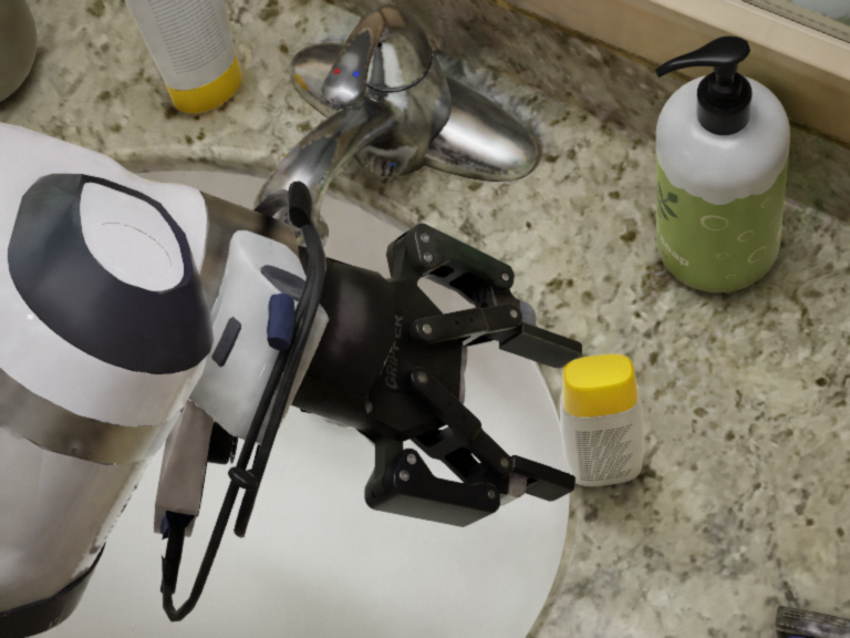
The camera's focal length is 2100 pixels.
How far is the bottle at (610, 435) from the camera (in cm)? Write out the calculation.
Real size ≈ 4.1 cm
Edges: (562, 441), (643, 432)
Size in the image = √((643 - 562)² + (441 - 432)²) = 81 px
Distance = focal length · real size / size in the image = 2100 · 4.1 / 81 = 106.3 cm
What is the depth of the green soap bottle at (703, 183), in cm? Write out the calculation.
Real size ≈ 6.5 cm
Edges: (656, 183), (785, 183)
Size in the image = 785 - 656 = 129 px
Distance = focal length · real size / size in the image = 2100 · 6.5 / 129 = 105.8 cm
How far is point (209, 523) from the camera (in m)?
1.261
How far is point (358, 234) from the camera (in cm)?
125.9
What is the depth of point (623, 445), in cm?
104.5
